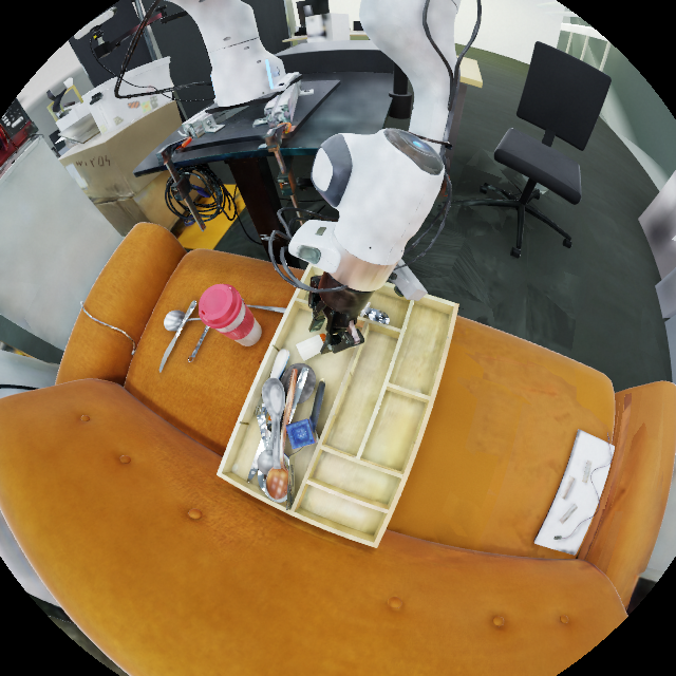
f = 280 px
In this image, the depth of pixel <90, 162> is roughly 31.5 in.
Between the brown utensil at <278, 488> and pixel <433, 66>, the one closer to the camera is pixel <433, 66>.
The spoon at <276, 395> and the brown utensil at <278, 488> are 6.4 in apart.
Going straight from the white board at <595, 467> to pixel <433, 66> covers 34.3 in.
